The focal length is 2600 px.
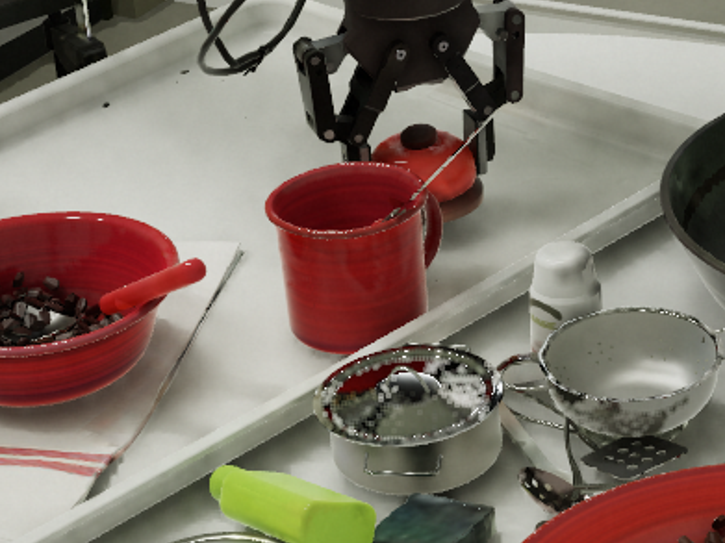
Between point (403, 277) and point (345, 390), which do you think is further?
point (403, 277)

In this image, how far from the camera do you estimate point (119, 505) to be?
1.31 m

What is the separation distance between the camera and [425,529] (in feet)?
4.16

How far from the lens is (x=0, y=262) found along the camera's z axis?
150.4 cm

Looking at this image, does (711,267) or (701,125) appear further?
(701,125)

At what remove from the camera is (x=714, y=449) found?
133.9 centimetres

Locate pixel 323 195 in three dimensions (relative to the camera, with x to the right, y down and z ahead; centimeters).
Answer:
(-2.2, -4.3, 148.5)

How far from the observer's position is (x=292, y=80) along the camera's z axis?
5.896 ft

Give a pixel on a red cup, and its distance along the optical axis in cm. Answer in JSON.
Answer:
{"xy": [351, 295], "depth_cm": 142.7}

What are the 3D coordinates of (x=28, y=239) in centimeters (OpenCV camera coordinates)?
(-19.3, -1.8, 150.6)

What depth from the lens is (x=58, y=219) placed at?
59.26 inches

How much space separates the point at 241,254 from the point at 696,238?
27.3 centimetres

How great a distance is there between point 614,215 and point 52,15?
1.806 ft

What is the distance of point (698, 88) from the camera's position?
173.9 cm

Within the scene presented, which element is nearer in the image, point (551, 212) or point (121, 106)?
point (551, 212)

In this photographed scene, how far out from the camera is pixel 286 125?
5.683ft

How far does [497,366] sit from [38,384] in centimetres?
24.6

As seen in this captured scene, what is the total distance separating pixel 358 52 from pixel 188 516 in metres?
0.32
